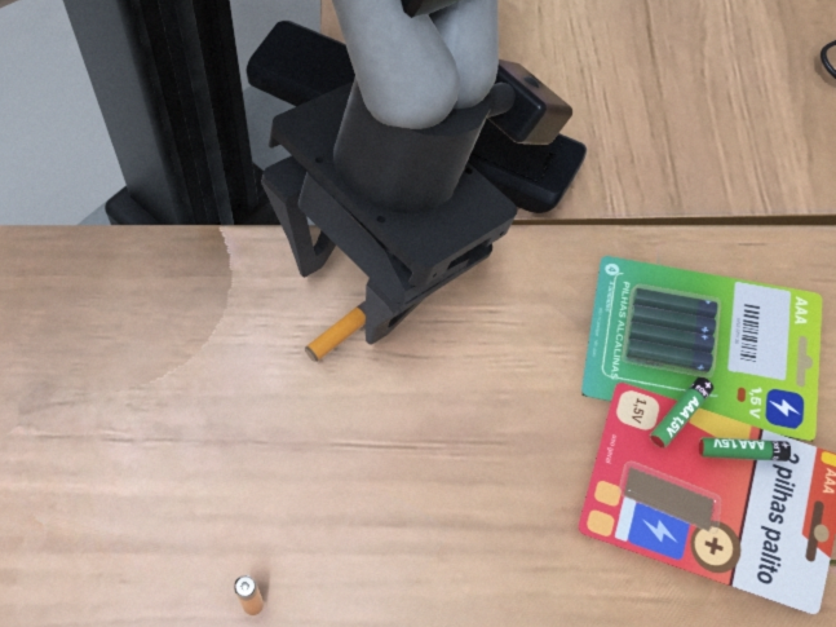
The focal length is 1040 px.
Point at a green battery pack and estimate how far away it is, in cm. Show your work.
Location: (662, 332)
Edges: (590, 327), (819, 368)
Size in the image = √((819 - 590)² + (368 - 327)²) = 233 px
Real size ≈ 12.2 cm
Depth = focal length · real size / size in the image = 1040 · 12.2 / 233 = 54.5 cm
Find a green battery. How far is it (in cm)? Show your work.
Location: (689, 400)
Edges: (655, 444), (708, 380)
Size in the image = √((708 - 655)² + (444 - 380)²) = 83 px
Real size ≈ 4.5 cm
Depth = focal length · real size / size in the image = 1040 · 4.5 / 83 = 56.4 cm
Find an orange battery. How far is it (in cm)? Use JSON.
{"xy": [323, 348], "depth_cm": 55.3}
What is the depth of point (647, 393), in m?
0.546
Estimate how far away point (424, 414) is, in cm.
54.7
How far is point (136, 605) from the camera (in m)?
0.506
